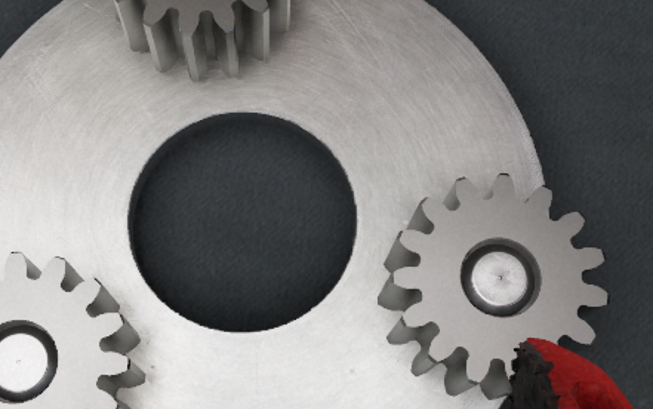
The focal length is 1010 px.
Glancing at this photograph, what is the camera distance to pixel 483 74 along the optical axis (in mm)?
237

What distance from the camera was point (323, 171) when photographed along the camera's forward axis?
23.7 cm

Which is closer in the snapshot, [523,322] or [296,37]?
[523,322]

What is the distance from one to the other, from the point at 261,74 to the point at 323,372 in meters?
0.070

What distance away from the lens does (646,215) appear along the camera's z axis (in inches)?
9.38

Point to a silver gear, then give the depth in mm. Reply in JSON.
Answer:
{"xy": [471, 340], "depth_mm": 193}

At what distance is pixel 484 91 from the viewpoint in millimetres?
236

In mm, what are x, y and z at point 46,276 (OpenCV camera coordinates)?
(-54, 14, 192)

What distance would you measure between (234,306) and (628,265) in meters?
0.090

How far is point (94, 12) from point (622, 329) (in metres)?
0.142

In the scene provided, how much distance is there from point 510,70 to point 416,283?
2.94 inches

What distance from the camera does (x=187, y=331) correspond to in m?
0.217

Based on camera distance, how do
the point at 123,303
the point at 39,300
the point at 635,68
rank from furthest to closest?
the point at 635,68 > the point at 123,303 > the point at 39,300

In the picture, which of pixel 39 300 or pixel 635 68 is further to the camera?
pixel 635 68

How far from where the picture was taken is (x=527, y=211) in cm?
20.1

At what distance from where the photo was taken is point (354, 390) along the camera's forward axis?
216mm

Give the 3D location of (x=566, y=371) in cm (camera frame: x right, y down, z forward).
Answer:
(2.5, 1.8, 10.9)

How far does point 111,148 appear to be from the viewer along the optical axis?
227mm
